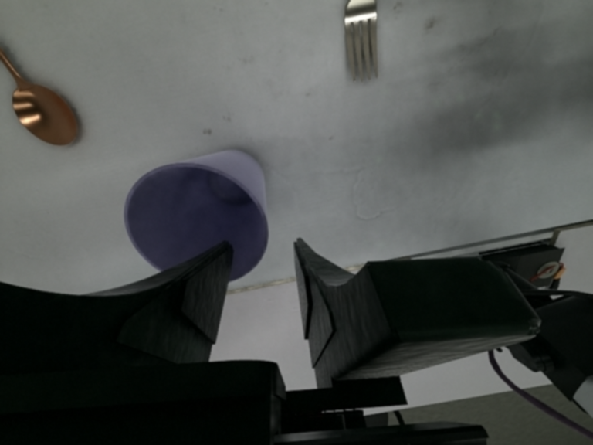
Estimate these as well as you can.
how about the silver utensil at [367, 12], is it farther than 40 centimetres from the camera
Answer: No.
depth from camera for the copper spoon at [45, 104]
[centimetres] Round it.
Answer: 20 centimetres.
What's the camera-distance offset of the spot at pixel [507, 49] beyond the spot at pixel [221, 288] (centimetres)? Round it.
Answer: 9 centimetres.
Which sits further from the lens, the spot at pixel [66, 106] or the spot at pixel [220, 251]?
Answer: The spot at pixel [66, 106].
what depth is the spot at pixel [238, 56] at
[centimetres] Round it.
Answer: 20 centimetres.
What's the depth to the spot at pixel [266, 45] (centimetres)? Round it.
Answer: 20 centimetres.
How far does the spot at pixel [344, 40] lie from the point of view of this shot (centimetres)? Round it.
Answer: 20 centimetres.
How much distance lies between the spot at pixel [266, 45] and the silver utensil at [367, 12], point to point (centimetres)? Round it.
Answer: 9 centimetres.
